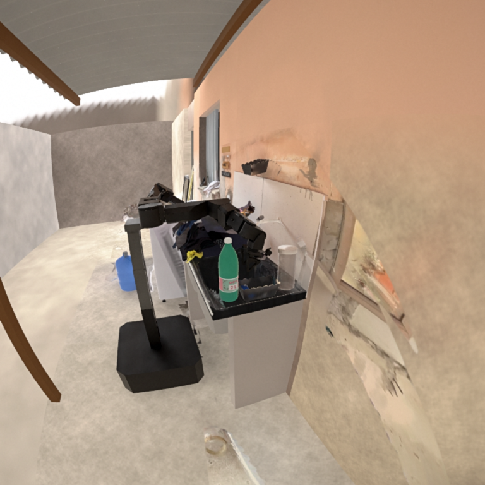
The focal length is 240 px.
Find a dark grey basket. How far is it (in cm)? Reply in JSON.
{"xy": [269, 288], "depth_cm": 106.8}
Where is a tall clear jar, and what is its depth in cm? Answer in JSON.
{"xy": [288, 274], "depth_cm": 112.2}
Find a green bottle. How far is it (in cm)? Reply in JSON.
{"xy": [232, 265], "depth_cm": 99.0}
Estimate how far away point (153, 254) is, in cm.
228.1
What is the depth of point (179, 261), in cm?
239.3
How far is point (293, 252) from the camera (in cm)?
109.4
